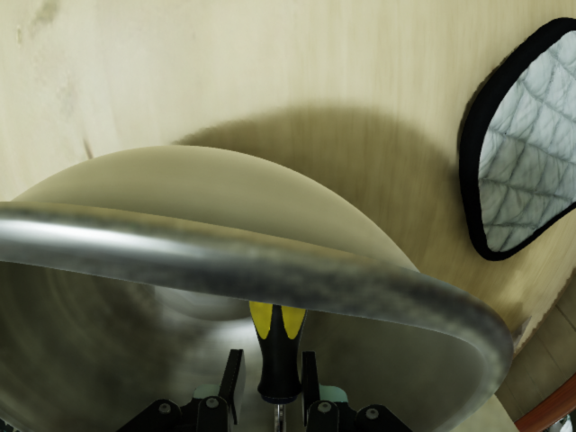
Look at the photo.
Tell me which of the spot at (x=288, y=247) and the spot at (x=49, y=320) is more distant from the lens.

the spot at (x=49, y=320)

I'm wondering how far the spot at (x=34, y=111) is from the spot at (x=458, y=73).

23 centimetres

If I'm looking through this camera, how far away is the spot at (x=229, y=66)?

11 centimetres

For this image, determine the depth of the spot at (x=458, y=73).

12 centimetres

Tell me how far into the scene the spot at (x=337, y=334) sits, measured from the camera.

17 centimetres

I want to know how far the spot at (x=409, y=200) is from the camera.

16 centimetres

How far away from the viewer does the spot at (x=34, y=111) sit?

10 centimetres

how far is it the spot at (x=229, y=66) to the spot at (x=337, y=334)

16 centimetres

